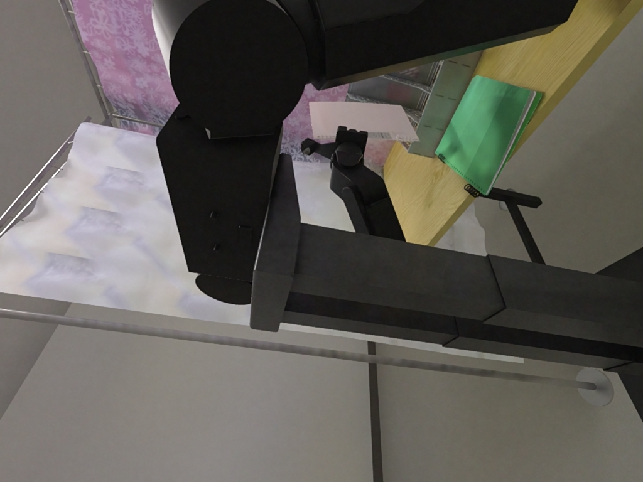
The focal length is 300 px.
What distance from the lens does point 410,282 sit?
1.107ft

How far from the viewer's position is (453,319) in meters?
0.433

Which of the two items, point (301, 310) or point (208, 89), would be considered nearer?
point (208, 89)

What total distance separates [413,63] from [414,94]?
79.8cm

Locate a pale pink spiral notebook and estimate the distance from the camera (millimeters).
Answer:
(355, 118), 773 millimeters

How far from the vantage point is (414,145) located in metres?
0.887

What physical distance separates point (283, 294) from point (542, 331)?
0.334 meters

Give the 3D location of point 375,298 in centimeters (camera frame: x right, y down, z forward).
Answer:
(6.2, 6.6, 34.6)

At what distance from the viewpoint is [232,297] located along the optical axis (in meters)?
0.593

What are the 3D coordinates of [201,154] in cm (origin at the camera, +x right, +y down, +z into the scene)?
(-12.2, -8.8, 30.7)

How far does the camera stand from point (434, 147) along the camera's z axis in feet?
2.933

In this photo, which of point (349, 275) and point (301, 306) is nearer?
point (349, 275)

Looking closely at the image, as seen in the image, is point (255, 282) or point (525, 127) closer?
point (255, 282)

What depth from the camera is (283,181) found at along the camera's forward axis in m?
0.374

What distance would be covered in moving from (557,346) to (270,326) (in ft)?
1.368

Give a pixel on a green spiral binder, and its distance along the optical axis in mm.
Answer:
[490,135], 649 mm

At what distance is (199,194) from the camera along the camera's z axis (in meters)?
0.352

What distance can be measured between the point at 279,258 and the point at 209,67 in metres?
0.177

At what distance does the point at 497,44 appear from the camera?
36.7 centimetres
